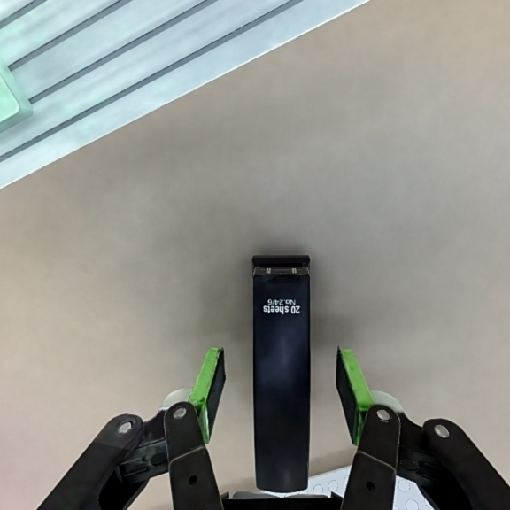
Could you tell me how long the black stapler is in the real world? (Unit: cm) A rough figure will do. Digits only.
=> 12
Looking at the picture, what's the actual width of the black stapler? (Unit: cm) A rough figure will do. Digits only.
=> 3
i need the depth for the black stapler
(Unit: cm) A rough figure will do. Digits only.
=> 13
